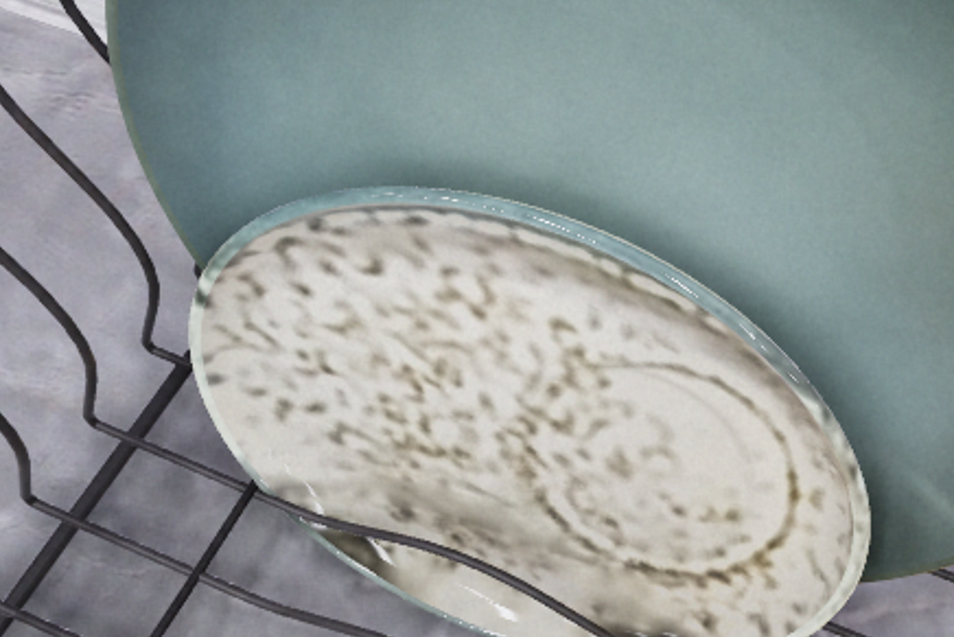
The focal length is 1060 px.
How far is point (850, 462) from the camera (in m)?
0.218
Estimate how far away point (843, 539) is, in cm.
23.5
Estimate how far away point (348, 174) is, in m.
0.246
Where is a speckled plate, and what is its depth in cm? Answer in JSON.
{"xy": [504, 425], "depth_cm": 25.6}
